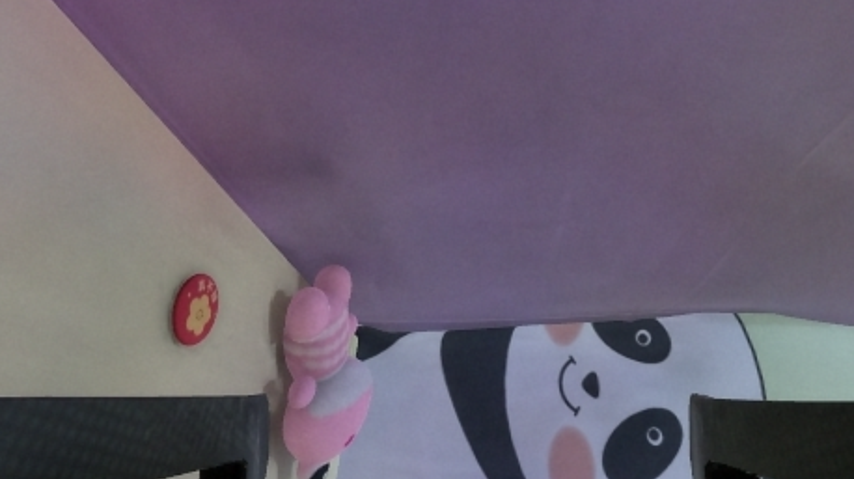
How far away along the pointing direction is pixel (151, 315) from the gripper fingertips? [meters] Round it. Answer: 0.23m
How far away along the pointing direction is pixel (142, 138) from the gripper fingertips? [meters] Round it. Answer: 0.21m
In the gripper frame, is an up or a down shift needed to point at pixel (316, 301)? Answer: Down
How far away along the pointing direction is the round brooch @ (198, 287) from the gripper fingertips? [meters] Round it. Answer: 0.26m
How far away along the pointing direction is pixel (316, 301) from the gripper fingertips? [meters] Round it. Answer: 0.39m
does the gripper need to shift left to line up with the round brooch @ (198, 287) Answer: Yep
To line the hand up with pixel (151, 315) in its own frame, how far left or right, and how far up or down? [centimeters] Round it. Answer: Left: 21cm, down: 3cm
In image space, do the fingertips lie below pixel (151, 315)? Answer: Yep
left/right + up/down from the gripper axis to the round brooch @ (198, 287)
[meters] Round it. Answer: Left: 0.21m, down: 0.02m
